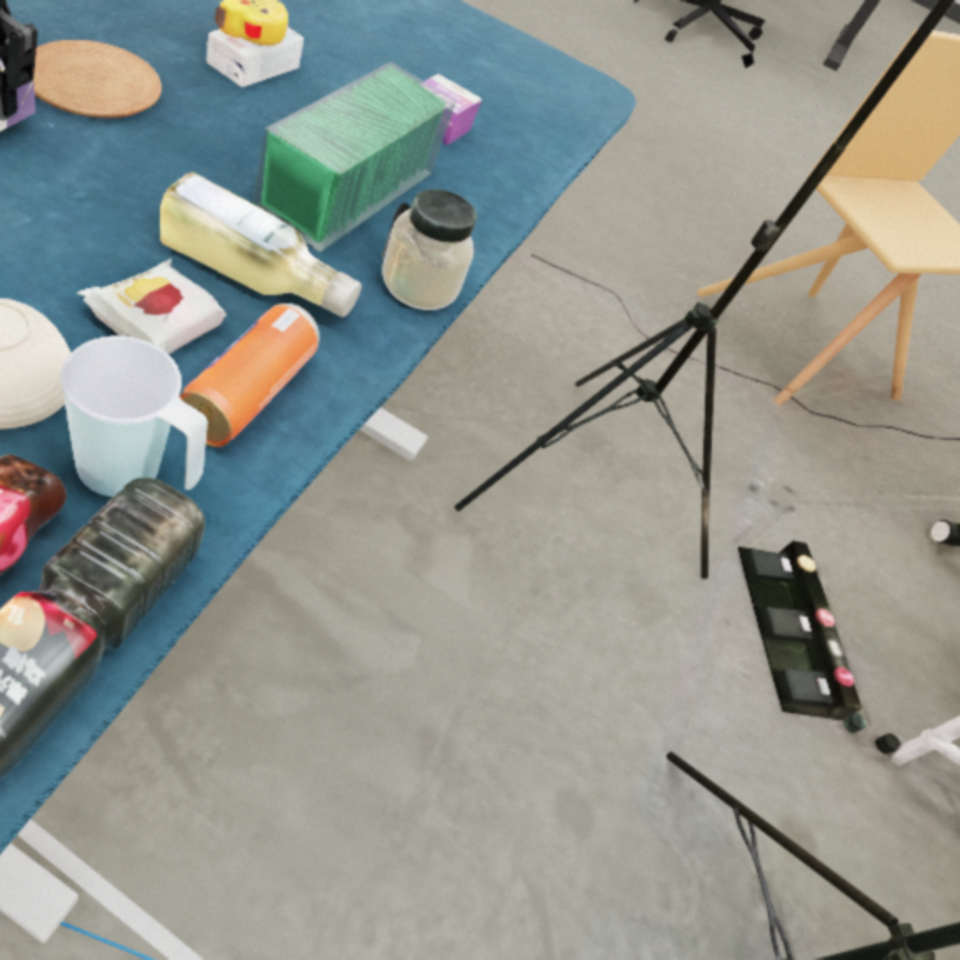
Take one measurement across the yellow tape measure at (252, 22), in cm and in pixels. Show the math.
True size ≈ 9.0 cm
Edge pixels: (215, 22), (288, 22)
Size in pixels = 288 - 215 = 73 px
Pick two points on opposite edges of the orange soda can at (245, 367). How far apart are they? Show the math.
True size ≈ 5.7 cm
Edge pixels: (226, 348), (274, 396)
Size in pixels = sqrt((274 - 226)^2 + (396 - 348)^2) = 68 px
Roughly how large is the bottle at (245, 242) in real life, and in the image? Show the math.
True size ≈ 17.7 cm
Edge pixels: (162, 200), (328, 284)
Size in pixels = sqrt((328 - 162)^2 + (284 - 200)^2) = 186 px
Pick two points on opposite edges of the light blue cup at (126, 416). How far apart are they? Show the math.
True size ≈ 8.8 cm
Edge pixels: (68, 426), (189, 406)
Size in pixels = sqrt((189 - 68)^2 + (426 - 406)^2) = 123 px
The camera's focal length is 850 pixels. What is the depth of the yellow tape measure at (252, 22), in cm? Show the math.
Depth = focal length * true size / size in pixels = 850 * 9.0 / 73 = 104.8 cm
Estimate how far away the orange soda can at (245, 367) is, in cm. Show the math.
Depth = focal length * true size / size in pixels = 850 * 5.7 / 68 = 71.2 cm
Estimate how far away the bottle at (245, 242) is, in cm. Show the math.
Depth = focal length * true size / size in pixels = 850 * 17.7 / 186 = 80.9 cm
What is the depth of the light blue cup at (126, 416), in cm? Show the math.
Depth = focal length * true size / size in pixels = 850 * 8.8 / 123 = 60.8 cm
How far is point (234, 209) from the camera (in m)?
0.81
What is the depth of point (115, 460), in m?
0.61
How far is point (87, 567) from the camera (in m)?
0.54
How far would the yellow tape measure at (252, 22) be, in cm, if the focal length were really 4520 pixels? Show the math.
Depth = focal length * true size / size in pixels = 4520 * 9.0 / 73 = 557.3 cm
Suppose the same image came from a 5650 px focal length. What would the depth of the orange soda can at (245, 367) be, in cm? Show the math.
Depth = focal length * true size / size in pixels = 5650 * 5.7 / 68 = 473.6 cm
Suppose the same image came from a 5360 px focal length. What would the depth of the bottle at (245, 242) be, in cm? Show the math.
Depth = focal length * true size / size in pixels = 5360 * 17.7 / 186 = 510.1 cm
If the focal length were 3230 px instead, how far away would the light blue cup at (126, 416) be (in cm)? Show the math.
Depth = focal length * true size / size in pixels = 3230 * 8.8 / 123 = 231.1 cm
